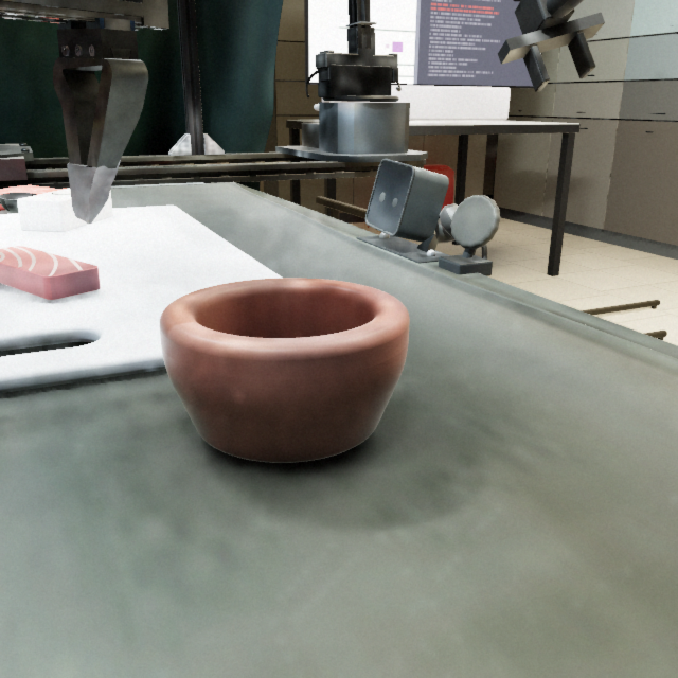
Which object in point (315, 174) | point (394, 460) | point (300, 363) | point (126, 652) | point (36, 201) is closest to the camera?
point (126, 652)

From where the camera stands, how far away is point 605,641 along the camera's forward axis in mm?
122

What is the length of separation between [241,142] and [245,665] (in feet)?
3.24

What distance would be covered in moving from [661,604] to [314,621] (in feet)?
0.22

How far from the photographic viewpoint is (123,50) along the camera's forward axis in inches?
12.21

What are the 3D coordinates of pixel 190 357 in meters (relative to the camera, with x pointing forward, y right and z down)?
(0.166, -0.036, 0.005)

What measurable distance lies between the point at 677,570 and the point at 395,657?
0.07 metres

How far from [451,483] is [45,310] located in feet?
0.64

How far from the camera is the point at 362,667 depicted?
0.12 m

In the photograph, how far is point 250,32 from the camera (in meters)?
1.02

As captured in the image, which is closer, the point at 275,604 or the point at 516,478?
the point at 275,604

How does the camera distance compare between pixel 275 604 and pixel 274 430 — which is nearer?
pixel 275 604

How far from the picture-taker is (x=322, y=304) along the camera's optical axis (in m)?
0.21

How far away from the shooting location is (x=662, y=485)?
171mm

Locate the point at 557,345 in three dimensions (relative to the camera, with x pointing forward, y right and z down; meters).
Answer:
(0.270, 0.087, 0.003)

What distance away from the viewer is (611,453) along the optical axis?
0.19 m

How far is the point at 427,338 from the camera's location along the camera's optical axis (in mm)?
277
